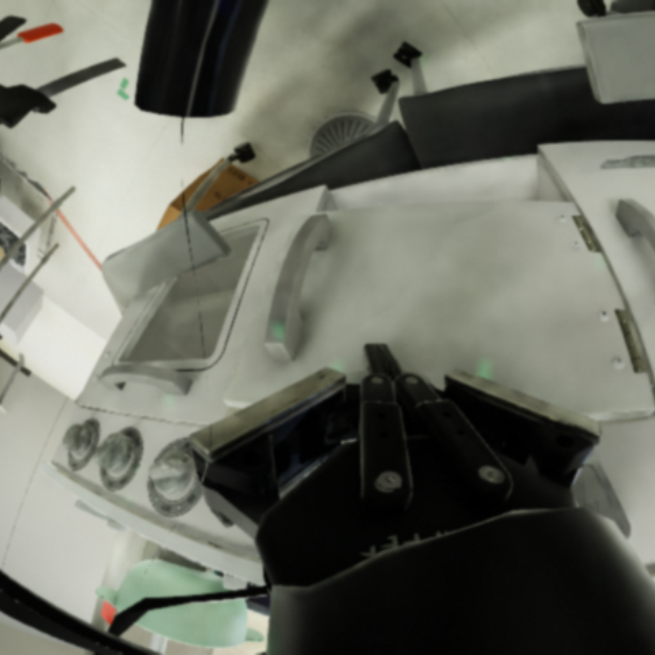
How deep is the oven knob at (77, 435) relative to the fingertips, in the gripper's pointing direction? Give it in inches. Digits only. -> 2.3
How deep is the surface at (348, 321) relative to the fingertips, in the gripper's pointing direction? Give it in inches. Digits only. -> 1.5
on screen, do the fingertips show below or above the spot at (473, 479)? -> above
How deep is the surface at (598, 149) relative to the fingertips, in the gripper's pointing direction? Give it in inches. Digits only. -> 5.0
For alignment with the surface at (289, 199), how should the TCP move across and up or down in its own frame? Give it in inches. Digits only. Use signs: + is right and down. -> [-2.4, -3.3]
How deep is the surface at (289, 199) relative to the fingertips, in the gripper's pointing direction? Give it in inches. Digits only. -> 10.5
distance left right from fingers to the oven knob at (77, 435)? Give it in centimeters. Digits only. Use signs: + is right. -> -26.0
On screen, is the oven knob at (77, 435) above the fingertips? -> no
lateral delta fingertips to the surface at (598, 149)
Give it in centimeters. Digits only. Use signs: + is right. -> +25.5
